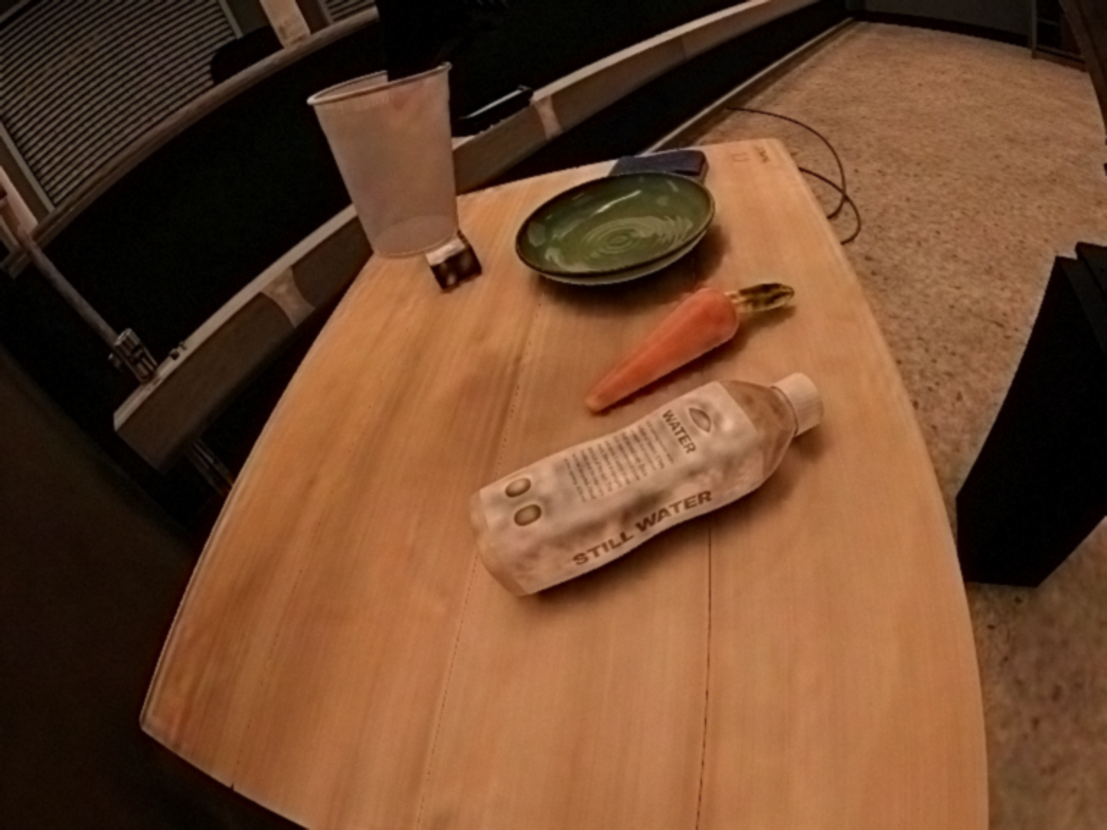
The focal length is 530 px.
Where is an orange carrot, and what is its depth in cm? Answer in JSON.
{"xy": [653, 355], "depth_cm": 36.4}
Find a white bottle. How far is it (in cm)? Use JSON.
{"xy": [672, 486], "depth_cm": 26.4}
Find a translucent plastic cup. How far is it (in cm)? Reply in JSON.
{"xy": [414, 175], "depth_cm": 29.9}
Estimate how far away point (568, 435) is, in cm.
37.2
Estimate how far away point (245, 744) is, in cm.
27.2
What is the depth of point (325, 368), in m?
0.543
